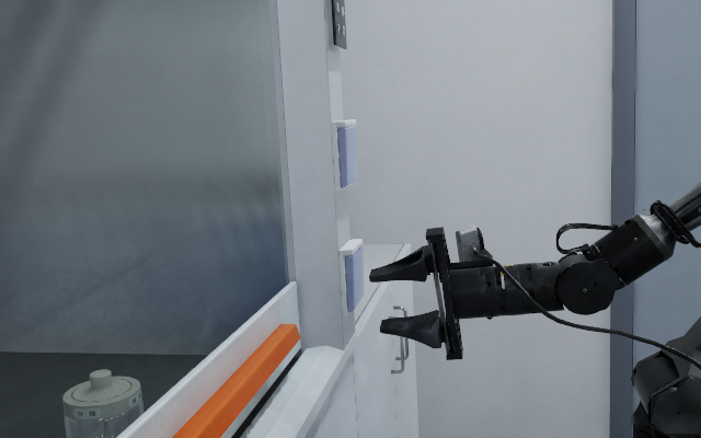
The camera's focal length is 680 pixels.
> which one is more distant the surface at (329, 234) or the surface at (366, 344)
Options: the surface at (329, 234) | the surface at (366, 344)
the surface at (366, 344)
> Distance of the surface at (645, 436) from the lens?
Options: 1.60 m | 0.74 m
0.74 m
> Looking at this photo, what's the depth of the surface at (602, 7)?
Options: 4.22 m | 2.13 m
2.13 m
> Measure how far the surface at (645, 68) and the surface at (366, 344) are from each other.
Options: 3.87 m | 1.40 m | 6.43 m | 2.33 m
1.40 m
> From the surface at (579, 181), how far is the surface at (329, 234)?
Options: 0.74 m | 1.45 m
1.45 m
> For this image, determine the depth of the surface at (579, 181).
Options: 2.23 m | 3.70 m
2.23 m
